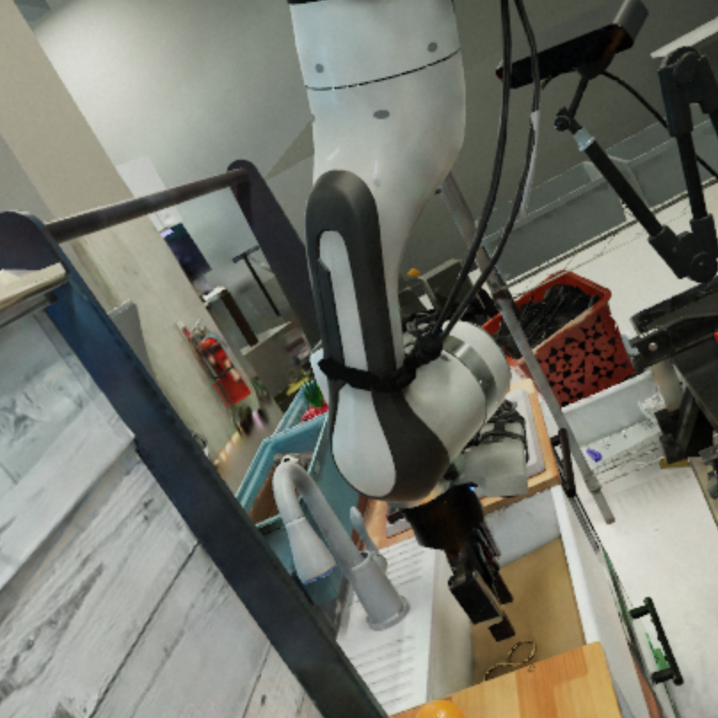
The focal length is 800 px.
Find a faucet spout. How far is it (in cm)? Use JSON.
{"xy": [288, 480], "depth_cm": 75.4}
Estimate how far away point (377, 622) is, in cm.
85.8
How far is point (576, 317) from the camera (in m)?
1.965
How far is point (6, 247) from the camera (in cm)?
57.9
